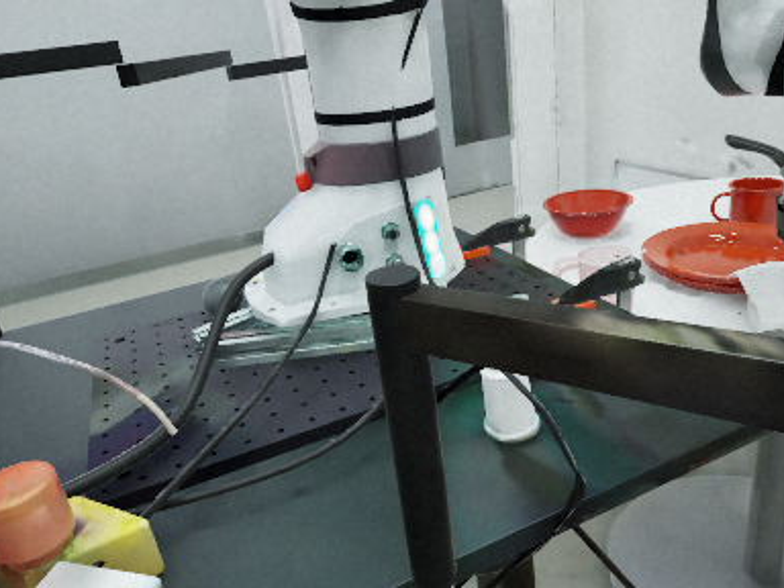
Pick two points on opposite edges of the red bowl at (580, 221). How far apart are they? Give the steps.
True size ≈ 13.6 cm
Edges: (549, 213), (626, 213)
Size in the image = 626 − 549 = 77 px
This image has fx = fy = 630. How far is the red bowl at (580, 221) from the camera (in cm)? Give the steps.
Depth = focal length × true size ÷ size in the image = 630 × 13.6 ÷ 77 = 111.3 cm
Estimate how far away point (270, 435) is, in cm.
47.9
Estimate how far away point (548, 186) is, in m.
2.448
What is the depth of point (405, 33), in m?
0.519
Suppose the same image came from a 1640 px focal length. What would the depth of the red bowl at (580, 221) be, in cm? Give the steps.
Depth = focal length × true size ÷ size in the image = 1640 × 13.6 ÷ 77 = 289.7 cm
